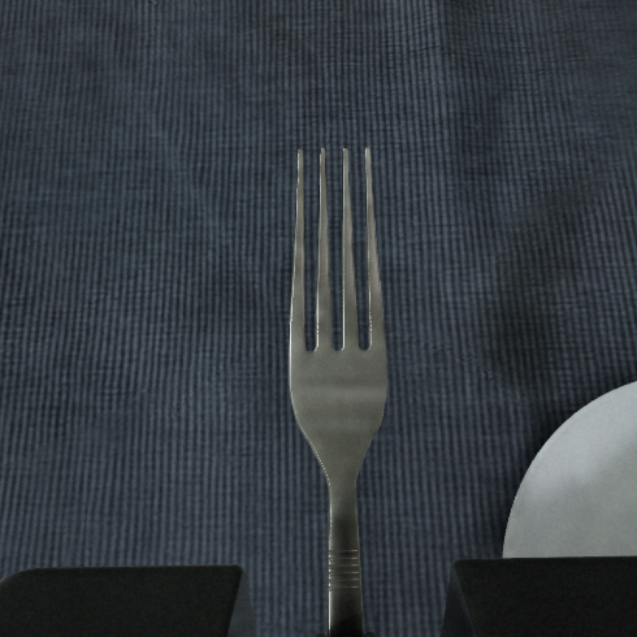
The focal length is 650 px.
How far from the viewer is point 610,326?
9.31 inches

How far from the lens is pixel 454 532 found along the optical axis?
0.219 m

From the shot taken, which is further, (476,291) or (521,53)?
(521,53)

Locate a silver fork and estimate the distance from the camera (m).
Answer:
[326, 398], 0.163 m

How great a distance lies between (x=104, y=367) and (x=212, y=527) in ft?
0.231

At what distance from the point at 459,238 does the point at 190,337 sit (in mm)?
109

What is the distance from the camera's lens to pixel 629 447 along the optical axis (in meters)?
0.216

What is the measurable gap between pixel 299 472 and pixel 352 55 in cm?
17.4

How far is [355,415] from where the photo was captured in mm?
162

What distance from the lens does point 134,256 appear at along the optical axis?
0.251 metres

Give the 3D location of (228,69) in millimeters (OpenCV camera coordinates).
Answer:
(-38, -106, 275)

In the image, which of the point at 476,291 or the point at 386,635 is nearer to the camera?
the point at 386,635

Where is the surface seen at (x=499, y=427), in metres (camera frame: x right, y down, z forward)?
(0.064, 0.038, 0.228)

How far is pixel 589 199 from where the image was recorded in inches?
9.89

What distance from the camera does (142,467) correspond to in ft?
0.745

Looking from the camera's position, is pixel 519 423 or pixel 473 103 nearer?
pixel 519 423

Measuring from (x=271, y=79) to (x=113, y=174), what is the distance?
7.7cm

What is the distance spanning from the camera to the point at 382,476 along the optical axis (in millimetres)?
225
